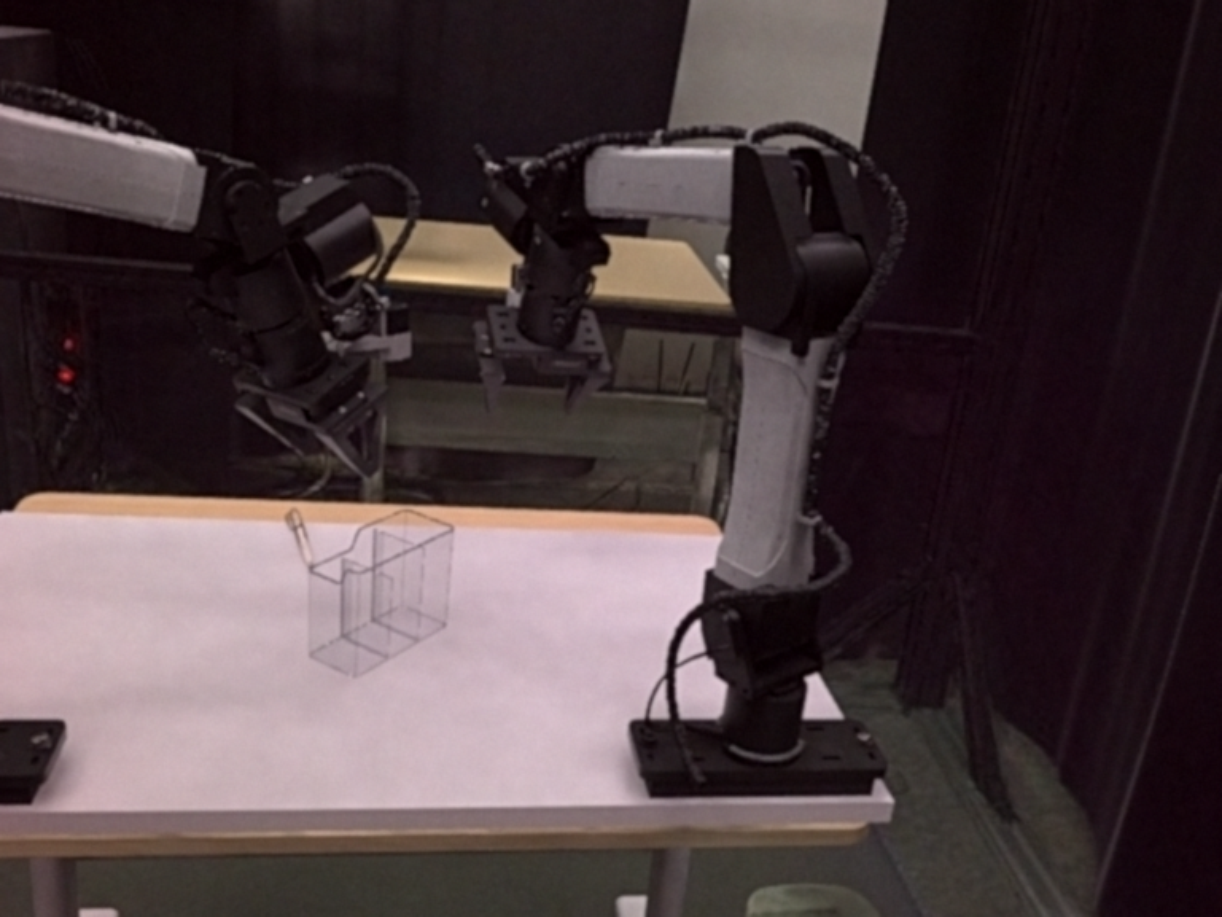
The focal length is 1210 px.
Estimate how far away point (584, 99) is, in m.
2.875
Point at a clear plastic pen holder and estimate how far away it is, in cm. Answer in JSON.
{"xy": [376, 596], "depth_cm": 102.3}
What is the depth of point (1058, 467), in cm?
217.3
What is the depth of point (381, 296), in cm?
102.4
